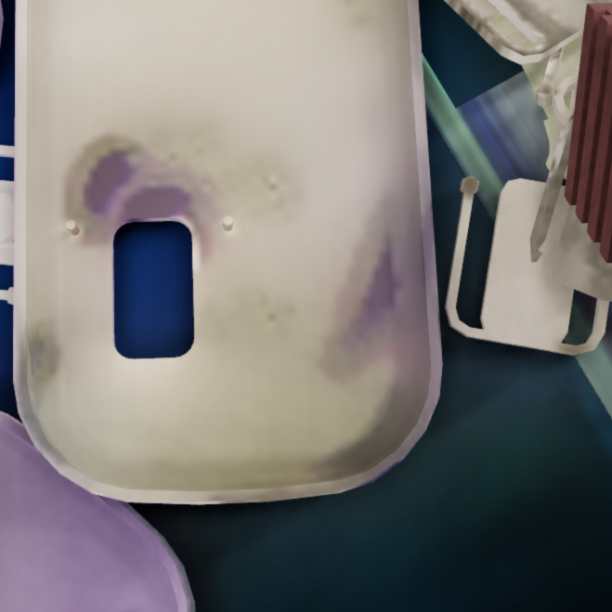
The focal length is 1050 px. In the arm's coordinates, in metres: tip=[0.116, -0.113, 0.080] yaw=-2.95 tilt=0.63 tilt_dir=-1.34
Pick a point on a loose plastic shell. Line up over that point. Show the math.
Loose plastic shell: at (247, 11)
Spot straight below the gripper: (266, 151)
Error right in the picture ~ -0.002 m
Error up in the picture ~ 0.018 m
Picture right, in the arm's axes = (cos(yaw), sin(yaw)) = (cos(-2.95), sin(-2.95)) = (-0.982, -0.190)
Picture up, in the arm's axes = (-sin(yaw), cos(yaw)) = (0.190, -0.982)
Move = error right * picture right + error up * picture up = -0.002 * (-0.982, -0.190) + 0.018 * (0.190, -0.982) = (0.005, -0.017) m
Target = tip + move = (0.116, -0.113) + (0.005, -0.017) = (0.121, -0.130) m
Length of the move = sqrt(0.005**2 + (-0.017)**2) = 0.018 m
Lined up before moving (within 0.02 m)? 0.018 < 0.02, so yes
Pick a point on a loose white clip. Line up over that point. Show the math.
Loose white clip: at (527, 316)
Spot straight below the gripper: (266, 151)
Error right in the picture ~ 0.031 m
Error up in the picture ~ -0.021 m
Picture right, in the arm's axes = (cos(yaw), sin(yaw)) = (cos(-2.95), sin(-2.95)) = (-0.982, -0.190)
Picture up, in the arm's axes = (-sin(yaw), cos(yaw)) = (0.190, -0.982)
Move = error right * picture right + error up * picture up = 0.031 * (-0.982, -0.190) + (-0.021) * (0.190, -0.982) = (-0.034, 0.015) m
Target = tip + move = (0.116, -0.113) + (-0.034, 0.015) = (0.082, -0.098) m
Length of the move = sqrt((-0.034)**2 + 0.015**2) = 0.037 m
Lined up before moving (within 0.02 m)? 0.037 >= 0.02, so no
